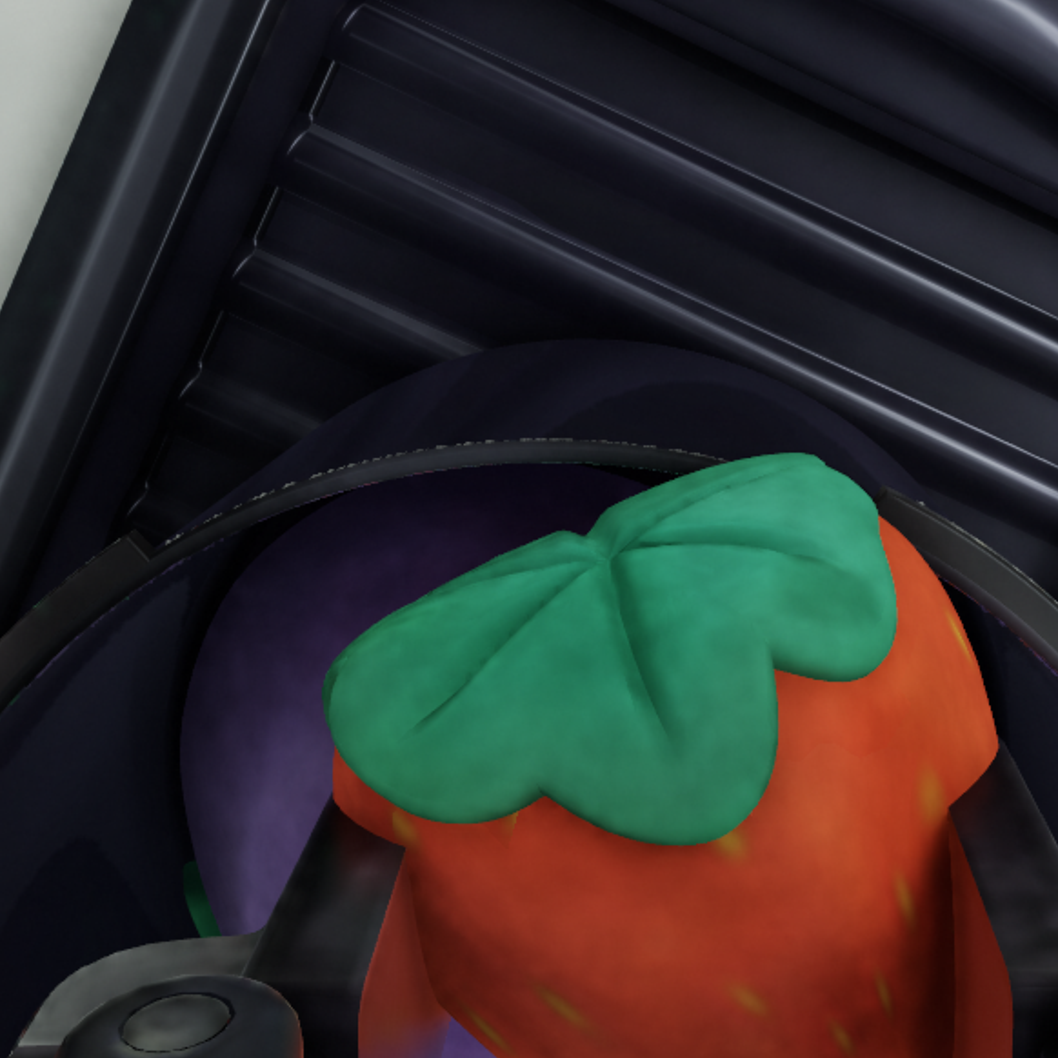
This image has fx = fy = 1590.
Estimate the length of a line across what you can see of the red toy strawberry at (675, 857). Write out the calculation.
Actual size ≈ 4.3 cm
Edges: (429, 983), (987, 699)
Size in pixels = √((987 - 429)² + (983 - 699)²) = 626 px
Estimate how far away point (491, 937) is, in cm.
9.9
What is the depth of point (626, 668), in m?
0.101
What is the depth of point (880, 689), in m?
0.105
